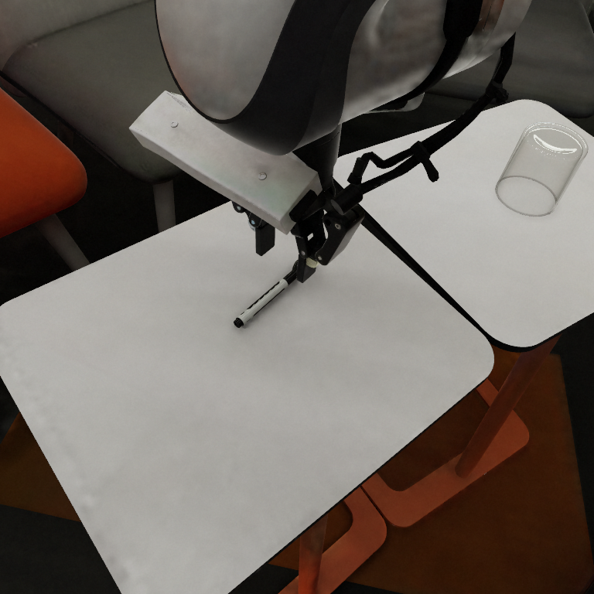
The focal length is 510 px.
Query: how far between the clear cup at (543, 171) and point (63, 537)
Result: around 1017 millimetres
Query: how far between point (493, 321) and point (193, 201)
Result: around 1188 millimetres
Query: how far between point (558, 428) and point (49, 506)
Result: around 1100 millimetres
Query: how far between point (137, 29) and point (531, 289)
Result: around 1163 millimetres
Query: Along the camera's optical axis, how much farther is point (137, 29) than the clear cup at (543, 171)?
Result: around 661 millimetres
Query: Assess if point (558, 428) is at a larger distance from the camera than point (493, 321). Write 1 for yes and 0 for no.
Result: 1
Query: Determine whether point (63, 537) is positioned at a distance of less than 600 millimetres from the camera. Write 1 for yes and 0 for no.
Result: 0
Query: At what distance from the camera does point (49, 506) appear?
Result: around 990 millimetres
